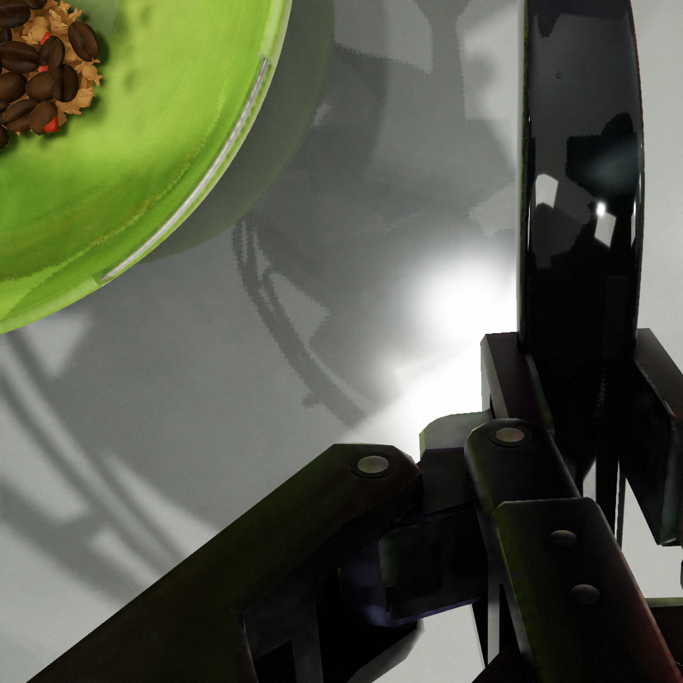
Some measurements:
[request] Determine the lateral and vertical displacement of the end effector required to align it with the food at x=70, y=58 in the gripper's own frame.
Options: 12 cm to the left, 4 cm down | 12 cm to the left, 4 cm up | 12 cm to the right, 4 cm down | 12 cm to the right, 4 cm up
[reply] 12 cm to the left, 4 cm up
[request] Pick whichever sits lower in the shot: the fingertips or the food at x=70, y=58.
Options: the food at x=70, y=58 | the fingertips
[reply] the fingertips
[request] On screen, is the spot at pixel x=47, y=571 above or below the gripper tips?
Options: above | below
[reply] below
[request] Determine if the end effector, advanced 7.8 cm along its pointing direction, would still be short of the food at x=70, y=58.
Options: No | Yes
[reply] Yes
